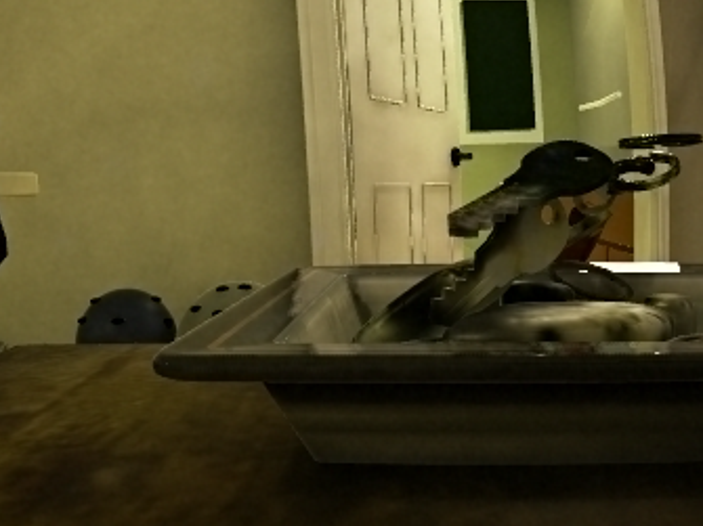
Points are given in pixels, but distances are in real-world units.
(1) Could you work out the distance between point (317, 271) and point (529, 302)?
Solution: Around 71 millimetres
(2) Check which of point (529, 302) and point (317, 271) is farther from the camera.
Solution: Point (317, 271)
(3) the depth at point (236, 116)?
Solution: Around 1748 millimetres
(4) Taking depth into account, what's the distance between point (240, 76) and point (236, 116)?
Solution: Around 93 millimetres
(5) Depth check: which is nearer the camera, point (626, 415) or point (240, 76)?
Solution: Point (626, 415)
